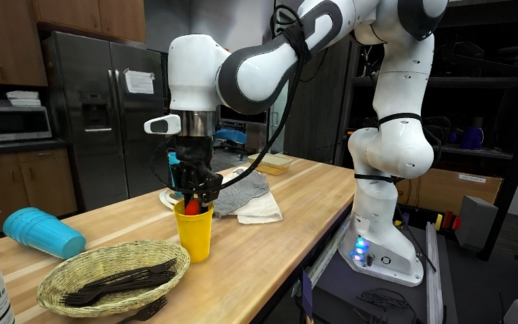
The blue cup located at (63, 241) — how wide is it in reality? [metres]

It measures about 0.082 m.

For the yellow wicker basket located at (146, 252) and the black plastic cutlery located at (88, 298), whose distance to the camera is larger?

The yellow wicker basket is the more distant one.

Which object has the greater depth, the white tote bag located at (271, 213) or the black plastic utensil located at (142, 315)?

The white tote bag, by depth.

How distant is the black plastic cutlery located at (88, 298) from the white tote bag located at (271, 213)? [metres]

0.456 m

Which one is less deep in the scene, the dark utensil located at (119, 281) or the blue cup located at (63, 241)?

The dark utensil is the nearer one.

